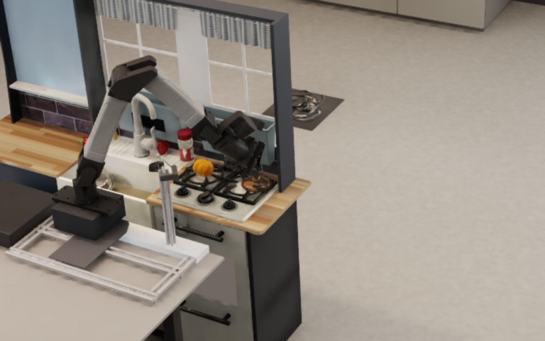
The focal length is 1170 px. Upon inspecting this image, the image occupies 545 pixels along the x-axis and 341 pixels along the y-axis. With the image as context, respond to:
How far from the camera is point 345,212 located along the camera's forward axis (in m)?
4.224

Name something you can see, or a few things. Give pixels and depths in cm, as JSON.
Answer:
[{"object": "clear container", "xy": [186, 147], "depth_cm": 347.3}, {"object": "orange pumpkin", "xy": [201, 165], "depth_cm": 338.1}, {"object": "tap spout", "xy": [140, 131], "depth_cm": 353.5}, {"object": "amber glass lid", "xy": [250, 181], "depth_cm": 333.1}]

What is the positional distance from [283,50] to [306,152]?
145.9cm

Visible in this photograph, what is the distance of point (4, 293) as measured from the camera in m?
3.006

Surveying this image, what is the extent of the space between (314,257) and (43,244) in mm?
1112

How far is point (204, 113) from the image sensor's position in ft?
10.219

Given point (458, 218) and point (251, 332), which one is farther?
point (458, 218)

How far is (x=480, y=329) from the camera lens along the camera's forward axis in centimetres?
362.2

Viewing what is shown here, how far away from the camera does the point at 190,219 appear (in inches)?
130.51

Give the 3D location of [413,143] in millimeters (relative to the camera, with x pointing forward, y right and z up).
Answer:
(4621, 556, 105)

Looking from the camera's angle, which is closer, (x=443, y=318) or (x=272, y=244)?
(x=272, y=244)

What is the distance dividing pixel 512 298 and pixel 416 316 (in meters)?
0.323

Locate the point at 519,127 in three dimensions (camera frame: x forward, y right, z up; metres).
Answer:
(4.693, 0.989, 0.172)

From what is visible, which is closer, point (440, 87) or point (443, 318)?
point (443, 318)

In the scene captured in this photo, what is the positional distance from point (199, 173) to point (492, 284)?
108.4 cm

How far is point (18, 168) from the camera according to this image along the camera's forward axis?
3601 millimetres

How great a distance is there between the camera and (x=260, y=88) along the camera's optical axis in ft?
16.716

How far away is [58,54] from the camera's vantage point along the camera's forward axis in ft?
11.860
